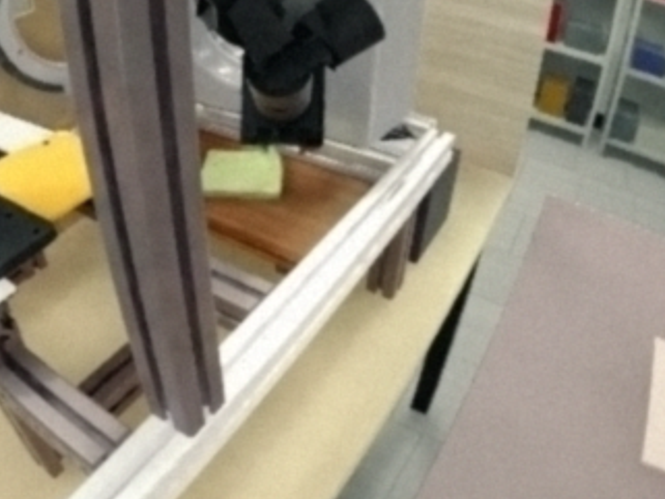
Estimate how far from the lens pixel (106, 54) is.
174 mm.

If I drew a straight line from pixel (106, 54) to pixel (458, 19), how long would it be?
807 mm.

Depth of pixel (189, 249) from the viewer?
252 mm.

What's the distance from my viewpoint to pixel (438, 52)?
902 mm.

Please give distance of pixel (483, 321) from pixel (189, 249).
1576 mm.

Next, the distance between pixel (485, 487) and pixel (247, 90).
460 mm.

